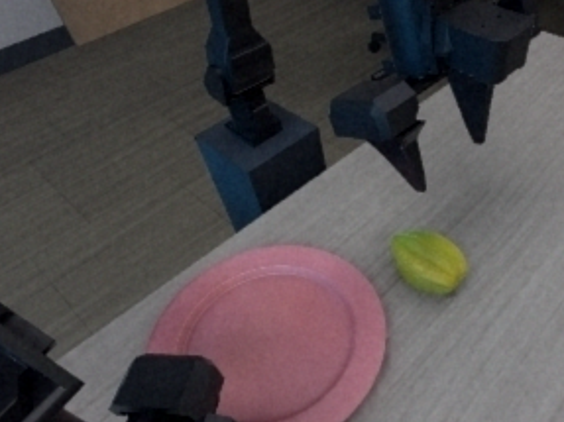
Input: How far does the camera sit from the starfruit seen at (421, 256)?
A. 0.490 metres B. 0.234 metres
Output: A. 0.490 metres
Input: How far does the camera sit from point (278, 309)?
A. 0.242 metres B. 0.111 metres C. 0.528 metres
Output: C. 0.528 metres
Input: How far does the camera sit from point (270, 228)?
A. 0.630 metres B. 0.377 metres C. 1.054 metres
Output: A. 0.630 metres
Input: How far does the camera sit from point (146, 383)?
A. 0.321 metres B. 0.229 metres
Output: A. 0.321 metres
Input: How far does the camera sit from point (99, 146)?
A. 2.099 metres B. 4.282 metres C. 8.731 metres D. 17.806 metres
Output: A. 2.099 metres
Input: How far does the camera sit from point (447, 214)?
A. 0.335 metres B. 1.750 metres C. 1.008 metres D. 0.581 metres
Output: D. 0.581 metres
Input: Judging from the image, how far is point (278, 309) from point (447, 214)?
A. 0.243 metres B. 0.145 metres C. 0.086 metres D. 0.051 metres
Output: A. 0.243 metres
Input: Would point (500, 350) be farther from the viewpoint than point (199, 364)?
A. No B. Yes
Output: B. Yes
